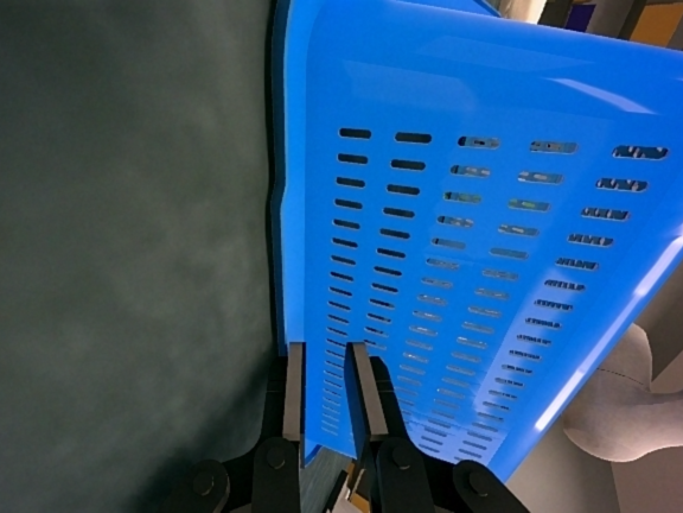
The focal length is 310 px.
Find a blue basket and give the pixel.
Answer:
(549, 309)

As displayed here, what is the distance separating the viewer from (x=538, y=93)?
7.8 centimetres

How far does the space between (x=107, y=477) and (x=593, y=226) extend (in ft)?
0.438

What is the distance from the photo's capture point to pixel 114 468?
0.215ft

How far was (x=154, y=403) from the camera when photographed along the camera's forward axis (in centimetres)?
7.2

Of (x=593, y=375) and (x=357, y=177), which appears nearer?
(x=357, y=177)

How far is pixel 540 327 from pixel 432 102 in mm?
76

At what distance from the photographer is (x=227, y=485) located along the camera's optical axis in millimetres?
75

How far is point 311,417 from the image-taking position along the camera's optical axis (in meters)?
0.177

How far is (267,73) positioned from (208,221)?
0.041 metres

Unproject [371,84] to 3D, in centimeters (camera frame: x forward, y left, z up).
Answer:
(8.5, -0.7, 4.6)

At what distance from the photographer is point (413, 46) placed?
8.1 centimetres

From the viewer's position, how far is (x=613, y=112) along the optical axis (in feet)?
0.252

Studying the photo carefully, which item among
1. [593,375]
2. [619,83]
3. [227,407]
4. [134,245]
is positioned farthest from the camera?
[593,375]

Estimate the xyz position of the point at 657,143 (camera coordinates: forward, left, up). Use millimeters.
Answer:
(78, -67, 25)

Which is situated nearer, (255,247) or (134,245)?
(134,245)

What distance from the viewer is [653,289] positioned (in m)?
0.097

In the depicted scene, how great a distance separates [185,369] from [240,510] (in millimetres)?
38
